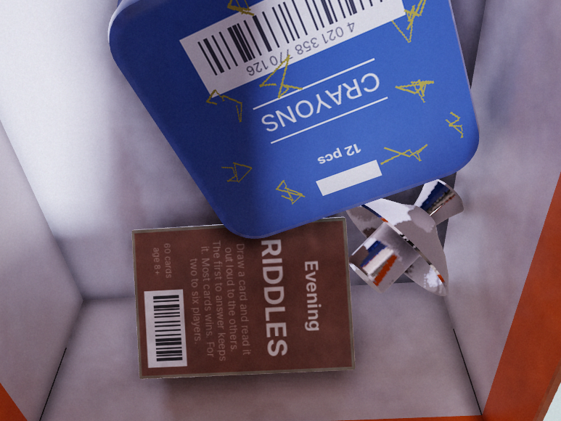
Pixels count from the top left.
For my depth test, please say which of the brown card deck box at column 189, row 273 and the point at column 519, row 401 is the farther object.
brown card deck box at column 189, row 273
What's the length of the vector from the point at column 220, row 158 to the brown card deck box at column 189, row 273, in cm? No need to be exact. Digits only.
4
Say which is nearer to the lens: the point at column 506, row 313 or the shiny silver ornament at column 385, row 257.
point at column 506, row 313
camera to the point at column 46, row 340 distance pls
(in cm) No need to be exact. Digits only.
15
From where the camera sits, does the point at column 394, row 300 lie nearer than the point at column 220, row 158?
no
